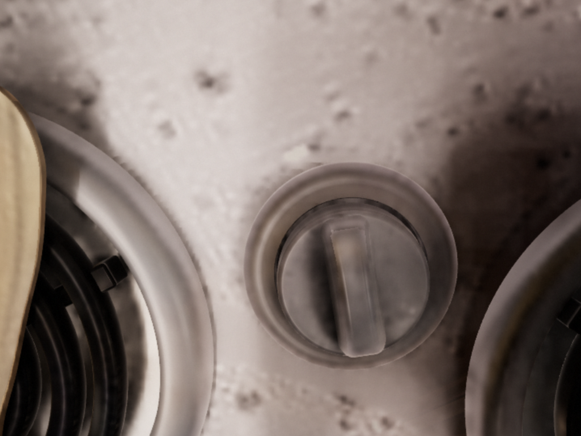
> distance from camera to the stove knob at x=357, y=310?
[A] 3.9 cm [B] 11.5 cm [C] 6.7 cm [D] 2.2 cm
[B] 11.5 cm
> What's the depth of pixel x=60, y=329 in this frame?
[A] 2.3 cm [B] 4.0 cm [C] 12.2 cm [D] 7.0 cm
[C] 12.2 cm
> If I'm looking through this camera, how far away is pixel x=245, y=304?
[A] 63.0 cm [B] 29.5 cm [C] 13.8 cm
[C] 13.8 cm
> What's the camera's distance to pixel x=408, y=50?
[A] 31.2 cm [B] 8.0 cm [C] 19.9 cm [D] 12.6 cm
[D] 12.6 cm
